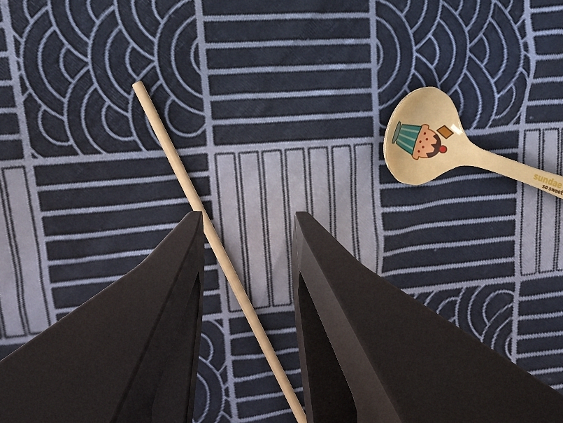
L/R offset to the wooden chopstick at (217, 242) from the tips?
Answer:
left: 1.2 centimetres
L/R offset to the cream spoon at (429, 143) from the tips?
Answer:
right: 8.5 centimetres
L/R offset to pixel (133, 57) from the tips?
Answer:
left: 4.6 centimetres
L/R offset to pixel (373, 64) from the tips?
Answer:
right: 5.7 centimetres
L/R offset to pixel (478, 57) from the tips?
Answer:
right: 10.8 centimetres
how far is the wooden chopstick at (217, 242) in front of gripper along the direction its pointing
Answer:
approx. 8.0 centimetres
